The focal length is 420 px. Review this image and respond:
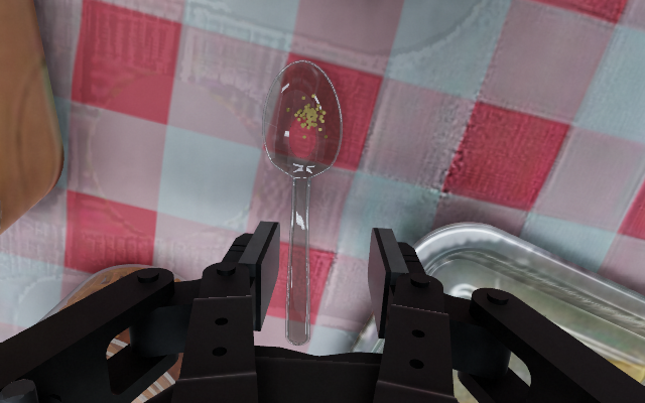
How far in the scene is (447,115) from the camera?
0.17 meters

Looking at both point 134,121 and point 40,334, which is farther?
point 134,121

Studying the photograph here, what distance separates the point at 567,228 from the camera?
0.19 metres

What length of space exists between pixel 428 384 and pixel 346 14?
5.50 inches

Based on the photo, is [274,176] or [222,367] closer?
[222,367]

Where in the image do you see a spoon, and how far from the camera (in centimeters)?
[292, 90], 16.9 centimeters

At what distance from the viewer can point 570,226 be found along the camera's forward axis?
0.624 ft

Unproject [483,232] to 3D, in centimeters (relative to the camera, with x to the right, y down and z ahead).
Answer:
(6.5, 1.2, 17.1)

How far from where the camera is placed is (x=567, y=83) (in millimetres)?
170

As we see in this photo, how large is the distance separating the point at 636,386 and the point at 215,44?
16.6 cm

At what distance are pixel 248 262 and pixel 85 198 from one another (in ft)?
0.37

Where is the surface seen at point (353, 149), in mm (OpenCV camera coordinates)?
(13, -22, 181)

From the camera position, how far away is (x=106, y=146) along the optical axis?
0.18m

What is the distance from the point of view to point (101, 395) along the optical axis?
9.0cm

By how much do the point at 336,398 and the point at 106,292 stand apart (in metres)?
0.06

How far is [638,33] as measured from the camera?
0.537 ft

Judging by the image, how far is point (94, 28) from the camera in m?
0.17
